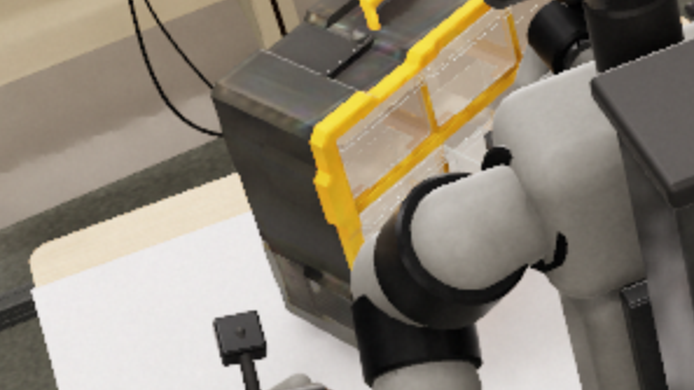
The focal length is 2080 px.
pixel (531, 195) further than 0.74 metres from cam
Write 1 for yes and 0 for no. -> 1
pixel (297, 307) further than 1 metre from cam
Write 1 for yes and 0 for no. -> 1
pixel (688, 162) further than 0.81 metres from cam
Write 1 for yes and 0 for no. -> 1
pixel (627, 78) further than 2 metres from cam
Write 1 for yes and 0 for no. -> 0
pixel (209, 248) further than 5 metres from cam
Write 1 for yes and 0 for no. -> 0
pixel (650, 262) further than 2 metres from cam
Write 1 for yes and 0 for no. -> 0
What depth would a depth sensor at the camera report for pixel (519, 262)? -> about 1.41 metres
